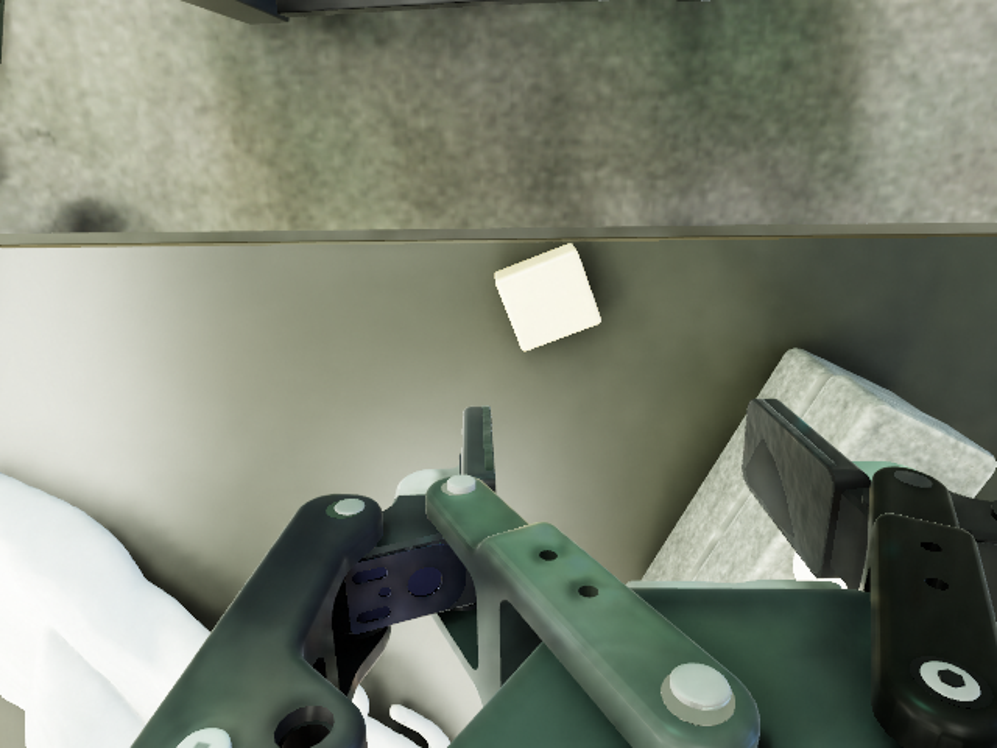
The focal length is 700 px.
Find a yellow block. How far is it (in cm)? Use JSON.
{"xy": [552, 299], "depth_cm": 25.8}
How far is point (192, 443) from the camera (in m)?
0.293
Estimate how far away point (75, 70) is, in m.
0.908
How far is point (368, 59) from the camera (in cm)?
91.0
